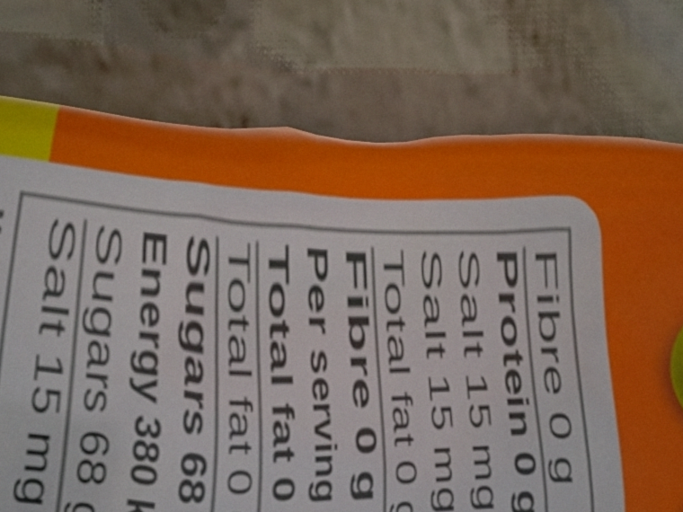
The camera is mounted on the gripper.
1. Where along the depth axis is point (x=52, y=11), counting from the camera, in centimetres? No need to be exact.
14 cm
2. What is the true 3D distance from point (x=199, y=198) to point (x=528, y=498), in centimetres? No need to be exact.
3 cm
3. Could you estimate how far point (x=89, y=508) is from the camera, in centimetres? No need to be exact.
8 cm
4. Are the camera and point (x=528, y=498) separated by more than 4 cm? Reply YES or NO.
YES
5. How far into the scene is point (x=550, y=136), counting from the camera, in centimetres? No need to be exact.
10 cm
